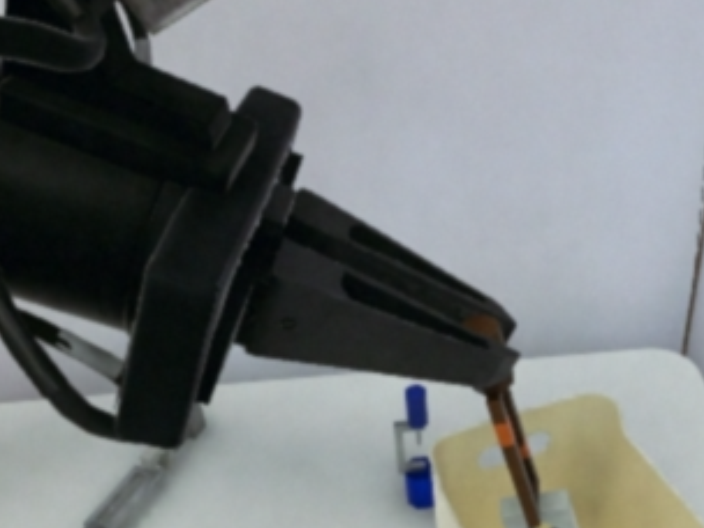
depth of the point at x=33, y=422
(A) 0.22 metres
(B) 1.10 metres
(C) 0.38 metres
(D) 0.65 metres
-> D
Compute the norm of the vector from the point at x=244, y=475 to the grey slotted bar at x=158, y=468.
(A) 0.03 metres
(B) 0.06 metres
-> B
Estimate the real-world distance between the point at x=353, y=239 and the blue handled bracket at x=413, y=475.
(A) 0.17 metres
(B) 0.54 metres
(C) 0.31 metres
(D) 0.10 metres
-> C
Tell me the distance from the viewpoint to the grey slotted bar at x=158, y=468.
(A) 0.99 metres
(B) 0.58 metres
(C) 1.68 metres
(D) 0.34 metres
-> B
Which is further off, the point at x=350, y=316 or the blue handled bracket at x=413, y=475?
(A) the blue handled bracket at x=413, y=475
(B) the point at x=350, y=316
-> A
what is distance of the point at x=244, y=475 to the camera
(A) 0.58 metres
(B) 1.22 metres
(C) 2.58 metres
-> A
